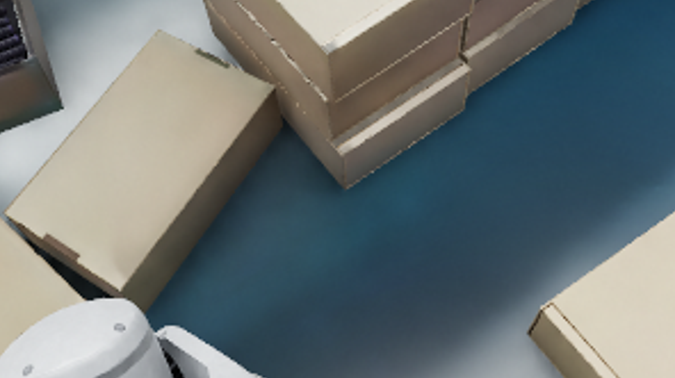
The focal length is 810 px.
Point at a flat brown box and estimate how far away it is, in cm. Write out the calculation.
Position in the image: (140, 196)
Edges: (70, 267), (223, 60)
Apparent size = sqrt((223 - 70)**2 + (267 - 60)**2) = 257 px
Actual size ~ 18.8 cm
Distance from the camera = focal length * actual size / apparent size = 810 * 18.8 / 257 = 59.3 cm
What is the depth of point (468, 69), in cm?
57.9
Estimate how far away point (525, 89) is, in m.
0.629
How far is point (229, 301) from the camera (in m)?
0.579
